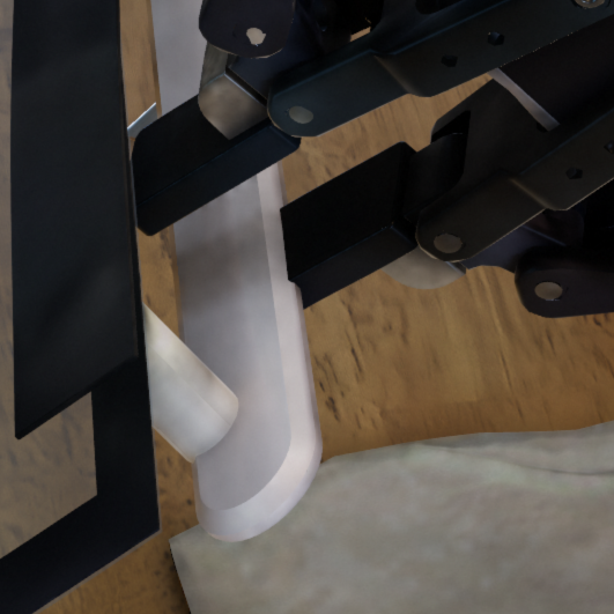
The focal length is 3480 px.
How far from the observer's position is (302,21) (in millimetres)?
562

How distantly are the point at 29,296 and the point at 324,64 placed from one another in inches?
2.52

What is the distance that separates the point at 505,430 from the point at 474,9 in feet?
0.701

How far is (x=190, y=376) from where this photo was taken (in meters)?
0.575

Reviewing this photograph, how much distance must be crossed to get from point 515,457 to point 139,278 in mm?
185

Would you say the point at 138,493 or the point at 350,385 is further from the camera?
the point at 350,385

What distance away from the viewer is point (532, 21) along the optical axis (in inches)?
21.32

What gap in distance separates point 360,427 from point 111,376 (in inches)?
7.98

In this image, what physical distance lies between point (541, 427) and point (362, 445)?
0.039m

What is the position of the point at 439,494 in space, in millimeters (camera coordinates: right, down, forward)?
(27, 39, 721)

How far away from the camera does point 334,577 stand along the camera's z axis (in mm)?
701

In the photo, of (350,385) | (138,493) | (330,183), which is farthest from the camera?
(350,385)

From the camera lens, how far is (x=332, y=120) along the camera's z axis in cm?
56.8

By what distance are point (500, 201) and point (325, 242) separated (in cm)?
3.8

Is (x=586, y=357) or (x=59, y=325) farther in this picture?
(x=586, y=357)

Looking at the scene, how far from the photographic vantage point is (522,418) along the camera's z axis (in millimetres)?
747

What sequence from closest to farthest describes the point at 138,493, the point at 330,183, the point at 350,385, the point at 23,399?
the point at 138,493 → the point at 23,399 → the point at 330,183 → the point at 350,385

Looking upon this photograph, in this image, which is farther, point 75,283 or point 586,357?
point 586,357

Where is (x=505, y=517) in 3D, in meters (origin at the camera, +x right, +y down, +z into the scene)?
(0.041, 0.043, 0.715)

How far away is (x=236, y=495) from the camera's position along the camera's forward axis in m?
0.567

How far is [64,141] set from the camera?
606 millimetres

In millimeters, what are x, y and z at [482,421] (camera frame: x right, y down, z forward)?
(38, 24, 746)

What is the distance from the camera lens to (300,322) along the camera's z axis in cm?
59.3
